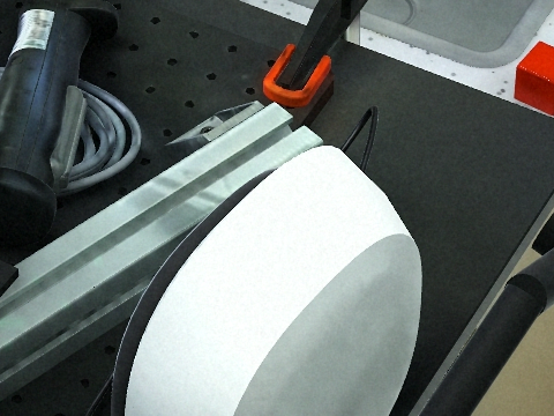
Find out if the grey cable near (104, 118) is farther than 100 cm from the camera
yes

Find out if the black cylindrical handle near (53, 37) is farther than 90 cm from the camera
yes

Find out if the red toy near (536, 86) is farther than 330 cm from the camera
no

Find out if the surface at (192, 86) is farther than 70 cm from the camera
yes

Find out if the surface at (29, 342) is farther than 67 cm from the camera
yes

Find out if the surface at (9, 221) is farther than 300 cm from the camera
no

